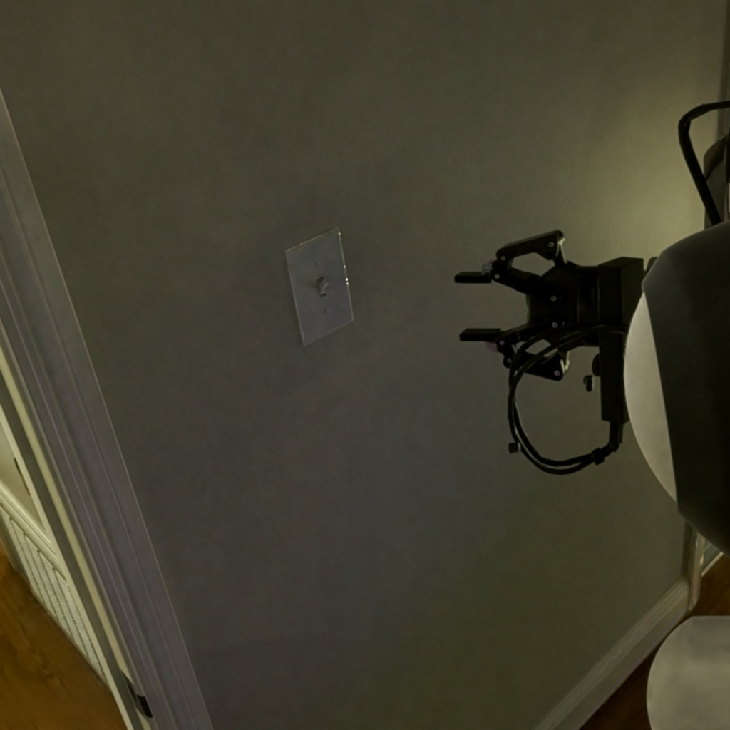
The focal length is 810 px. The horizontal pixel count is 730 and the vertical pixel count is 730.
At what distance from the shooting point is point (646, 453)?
9.82 inches

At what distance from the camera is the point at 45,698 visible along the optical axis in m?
2.146

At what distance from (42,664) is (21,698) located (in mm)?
112

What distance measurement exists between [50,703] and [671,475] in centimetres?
227.1

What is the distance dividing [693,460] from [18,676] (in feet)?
7.881

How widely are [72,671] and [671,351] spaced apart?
7.659 feet

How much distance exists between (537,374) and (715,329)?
569 millimetres

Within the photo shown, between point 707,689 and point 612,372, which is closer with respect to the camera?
point 707,689

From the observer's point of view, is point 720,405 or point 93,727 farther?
point 93,727

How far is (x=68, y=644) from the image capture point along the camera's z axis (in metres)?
2.304

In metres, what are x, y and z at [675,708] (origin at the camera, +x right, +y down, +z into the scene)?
(0.175, 0.194, 0.459)

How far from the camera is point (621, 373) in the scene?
0.651 meters

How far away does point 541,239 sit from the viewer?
735 millimetres

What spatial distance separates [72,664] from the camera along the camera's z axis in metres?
2.237

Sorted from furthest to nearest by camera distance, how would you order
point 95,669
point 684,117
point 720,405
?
point 95,669
point 684,117
point 720,405

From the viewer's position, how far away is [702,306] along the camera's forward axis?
217 millimetres

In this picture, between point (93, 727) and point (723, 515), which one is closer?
point (723, 515)

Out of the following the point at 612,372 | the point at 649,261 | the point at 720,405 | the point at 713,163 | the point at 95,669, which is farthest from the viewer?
the point at 95,669

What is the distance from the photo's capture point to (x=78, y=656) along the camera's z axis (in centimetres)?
226.1

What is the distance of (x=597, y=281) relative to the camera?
662 mm

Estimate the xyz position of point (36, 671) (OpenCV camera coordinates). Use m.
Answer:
(-0.901, 0.840, 2.234)

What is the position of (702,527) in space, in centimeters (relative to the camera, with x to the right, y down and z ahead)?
(9.9, 4.7, 23.8)

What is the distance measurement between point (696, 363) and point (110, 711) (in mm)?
2199
